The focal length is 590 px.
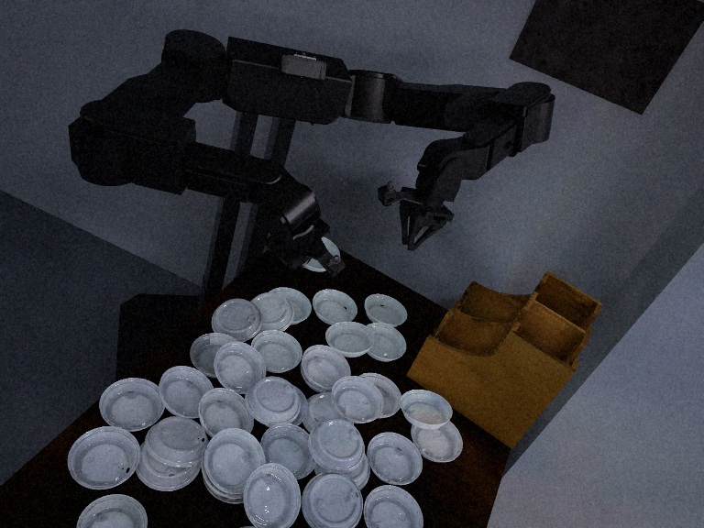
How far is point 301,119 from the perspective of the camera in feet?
4.322

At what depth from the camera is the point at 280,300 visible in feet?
3.611

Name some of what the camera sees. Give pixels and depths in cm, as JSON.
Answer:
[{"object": "cup lid", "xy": [356, 344], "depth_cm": 109.1}, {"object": "brown wooden holder", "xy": [512, 384], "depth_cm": 98.4}]

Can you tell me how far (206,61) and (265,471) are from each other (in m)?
0.789

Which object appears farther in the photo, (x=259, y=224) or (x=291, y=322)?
(x=259, y=224)

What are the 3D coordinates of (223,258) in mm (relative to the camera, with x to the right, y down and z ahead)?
(-369, -17, 1700)

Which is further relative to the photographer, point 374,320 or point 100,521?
point 374,320

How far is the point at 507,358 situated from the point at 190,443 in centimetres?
50.9

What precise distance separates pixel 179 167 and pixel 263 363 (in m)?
0.345

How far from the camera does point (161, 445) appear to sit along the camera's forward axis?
814mm

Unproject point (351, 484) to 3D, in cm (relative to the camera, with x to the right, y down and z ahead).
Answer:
(-0.1, 31.9, 85.8)

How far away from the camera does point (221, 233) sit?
1.638 meters

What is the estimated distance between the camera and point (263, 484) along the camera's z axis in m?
0.827

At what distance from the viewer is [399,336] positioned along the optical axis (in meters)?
1.156

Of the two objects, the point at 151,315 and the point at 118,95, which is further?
the point at 151,315

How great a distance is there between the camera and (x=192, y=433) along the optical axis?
0.859m

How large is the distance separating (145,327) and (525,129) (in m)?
1.469

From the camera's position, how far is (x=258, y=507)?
2.650ft
